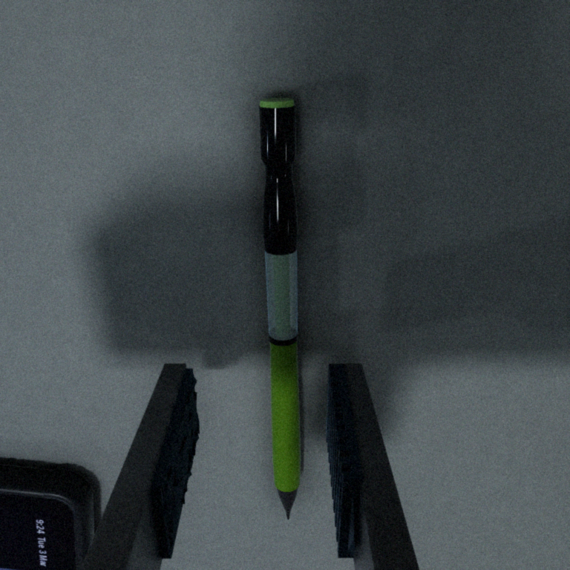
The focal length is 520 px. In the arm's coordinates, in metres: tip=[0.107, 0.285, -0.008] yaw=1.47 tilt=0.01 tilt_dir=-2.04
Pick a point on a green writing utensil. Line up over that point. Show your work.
Green writing utensil: pixel (284, 295)
Spot straight below the gripper: (267, 349)
Error right in the image: about 0.006 m
Error up in the image: about 0.025 m
Image right, in the arm's axes = (cos(yaw), sin(yaw)) = (cos(1.47), sin(1.47)) = (0.101, 0.995)
Image up, in the arm's axes = (-sin(yaw), cos(yaw)) = (-0.995, 0.101)
Move = error right * image right + error up * image up = 0.006 * (0.101, 0.995) + 0.025 * (-0.995, 0.101) = (-0.024, 0.008) m
Target = tip + move = (0.107, 0.285) + (-0.024, 0.008) = (0.083, 0.293) m
Distance to move = sqrt((-0.024)^2 + 0.008^2) = 0.025 m
Lined up already (within 0.02 m)? 0.025 >= 0.02, so no
